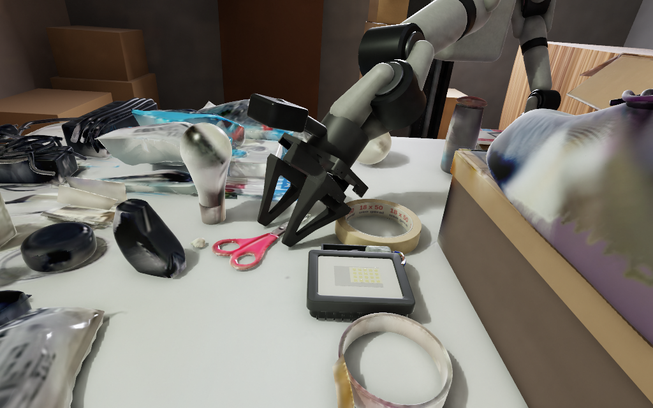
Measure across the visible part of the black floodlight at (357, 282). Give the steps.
Actual size ≈ 8.9 cm
Edge pixels: (307, 281), (409, 284)
Size in the image = √((409 − 307)² + (284 − 281)²) = 102 px
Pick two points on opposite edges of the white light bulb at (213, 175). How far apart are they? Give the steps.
Actual size ≈ 10.6 cm
Edge pixels: (197, 123), (225, 211)
Size in the image = √((225 − 197)² + (211 − 123)²) = 92 px
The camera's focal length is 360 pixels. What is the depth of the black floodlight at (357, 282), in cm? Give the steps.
Depth = focal length × actual size / size in the image = 360 × 8.9 / 102 = 31.4 cm
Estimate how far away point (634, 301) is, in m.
0.15
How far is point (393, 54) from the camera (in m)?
0.38
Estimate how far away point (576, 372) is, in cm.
20.0
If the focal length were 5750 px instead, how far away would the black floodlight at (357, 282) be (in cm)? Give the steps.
Depth = focal length × actual size / size in the image = 5750 × 8.9 / 102 = 501.7 cm
